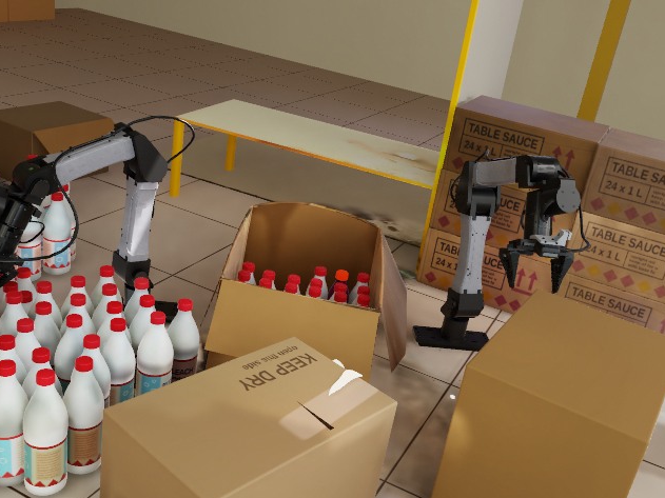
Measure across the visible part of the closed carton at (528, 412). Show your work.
Physical size ≈ 28.9 cm
Opposite edges: (459, 388), (644, 454)
Size in pixels = √((644 − 459)² + (454 − 388)²) = 196 px
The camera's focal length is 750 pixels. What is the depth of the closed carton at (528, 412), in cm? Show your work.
Depth = focal length × physical size / size in pixels = 750 × 28.9 / 196 = 110.6 cm
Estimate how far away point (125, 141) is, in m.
1.584
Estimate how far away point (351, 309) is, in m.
1.529
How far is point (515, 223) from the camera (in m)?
2.048
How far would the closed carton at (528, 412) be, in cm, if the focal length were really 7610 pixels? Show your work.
Depth = focal length × physical size / size in pixels = 7610 × 28.9 / 196 = 1122.1 cm
